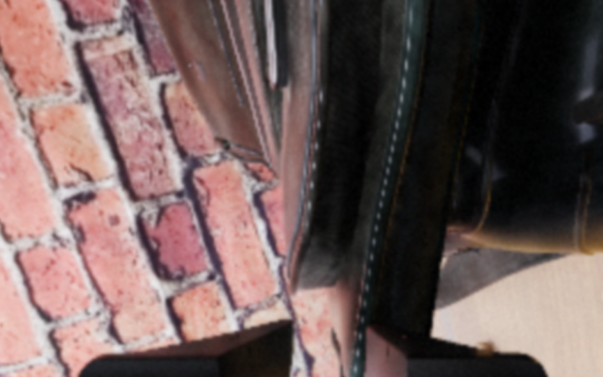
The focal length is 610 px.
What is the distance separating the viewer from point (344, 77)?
14.6 cm

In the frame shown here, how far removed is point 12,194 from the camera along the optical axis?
0.695 meters

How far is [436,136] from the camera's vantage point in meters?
0.150

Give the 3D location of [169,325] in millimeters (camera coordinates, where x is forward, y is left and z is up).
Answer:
(741, 157, -170)

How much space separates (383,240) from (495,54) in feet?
0.214

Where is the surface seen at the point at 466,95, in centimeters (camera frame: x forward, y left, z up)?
(14.9, -4.1, 2.2)

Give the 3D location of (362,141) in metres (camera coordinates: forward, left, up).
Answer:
(0.157, -0.017, 0.011)

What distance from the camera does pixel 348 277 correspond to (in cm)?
17.9

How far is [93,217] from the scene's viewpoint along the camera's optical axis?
28.00 inches

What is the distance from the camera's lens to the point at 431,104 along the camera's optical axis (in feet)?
0.474

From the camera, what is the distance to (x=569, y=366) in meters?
0.370

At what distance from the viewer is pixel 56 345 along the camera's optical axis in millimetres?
716

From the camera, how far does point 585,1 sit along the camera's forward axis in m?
0.152
